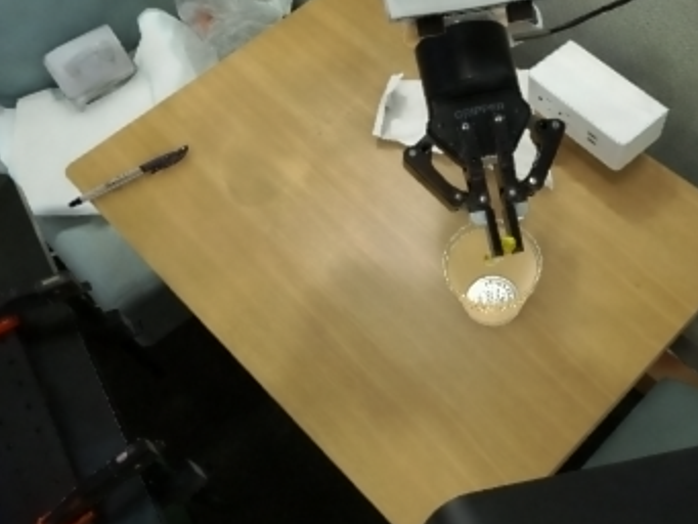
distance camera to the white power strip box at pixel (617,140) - 0.6 m
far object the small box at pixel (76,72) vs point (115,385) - point (115,385)
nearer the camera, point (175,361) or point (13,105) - point (13,105)
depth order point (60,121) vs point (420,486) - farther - point (60,121)
